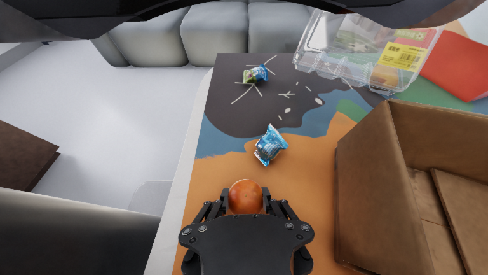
Question: The blue green packet @ column 254, row 74: lateral and vertical shift needed to align the TCP?
Answer: Right: 2.0 cm, up: 17.9 cm.

Question: What is the forward (approach-axis) distance from the jaw tips to the blue green packet @ column 254, row 74?
Answer: About 14.6 cm.

Question: What's the sideways correction so the jaws line up with the blue snack packet @ column 269, row 143?
Answer: Right: 3.3 cm.

Question: Along the approach vector, what's the offset from the TCP to the blue snack packet @ column 269, row 143?
Answer: About 3.1 cm.

Question: In the tool frame, what's the up-or-down component of the offset to the blue snack packet @ column 269, row 143 from the tool axis?
Answer: Up: 5.5 cm.

